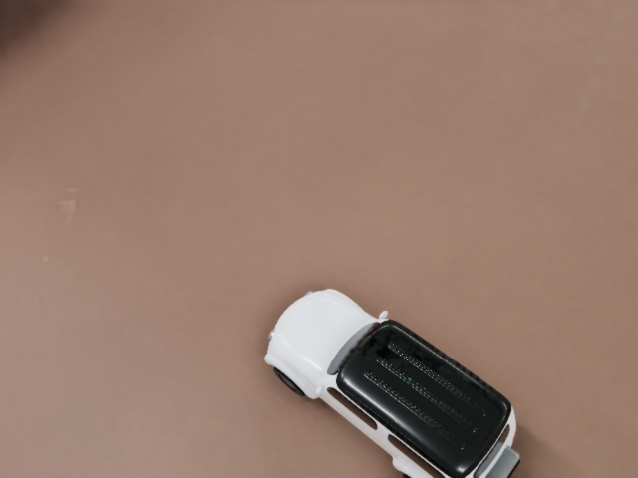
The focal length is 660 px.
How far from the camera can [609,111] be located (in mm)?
399

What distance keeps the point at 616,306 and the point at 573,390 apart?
0.172 ft

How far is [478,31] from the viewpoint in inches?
17.54

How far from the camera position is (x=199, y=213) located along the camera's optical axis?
0.392 metres

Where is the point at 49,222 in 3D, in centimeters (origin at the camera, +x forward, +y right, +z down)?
(40.1, -16.5, -1.0)

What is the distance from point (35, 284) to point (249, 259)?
0.126 m

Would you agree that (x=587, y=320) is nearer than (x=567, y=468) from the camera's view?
No

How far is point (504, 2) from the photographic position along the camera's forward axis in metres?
0.457

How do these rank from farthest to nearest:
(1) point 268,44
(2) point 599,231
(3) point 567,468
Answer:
(1) point 268,44 > (2) point 599,231 > (3) point 567,468

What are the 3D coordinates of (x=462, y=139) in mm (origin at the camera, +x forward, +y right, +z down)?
(400, 87, -60)

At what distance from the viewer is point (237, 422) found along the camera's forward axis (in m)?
0.324

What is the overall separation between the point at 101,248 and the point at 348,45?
0.702ft

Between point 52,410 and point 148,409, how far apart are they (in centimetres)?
5.1

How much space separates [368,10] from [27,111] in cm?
24.8

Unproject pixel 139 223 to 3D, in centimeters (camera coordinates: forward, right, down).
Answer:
(39.3, -10.8, -0.9)

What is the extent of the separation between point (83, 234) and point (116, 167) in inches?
1.99

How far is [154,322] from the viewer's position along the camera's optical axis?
358 mm

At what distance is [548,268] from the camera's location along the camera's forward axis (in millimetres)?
349

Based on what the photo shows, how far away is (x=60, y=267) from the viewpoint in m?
0.383

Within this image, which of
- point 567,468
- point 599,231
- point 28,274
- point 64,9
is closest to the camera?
point 567,468

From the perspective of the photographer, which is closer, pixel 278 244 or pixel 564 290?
pixel 564 290

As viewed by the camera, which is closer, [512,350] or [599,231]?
[512,350]

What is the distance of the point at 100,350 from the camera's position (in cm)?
35.3
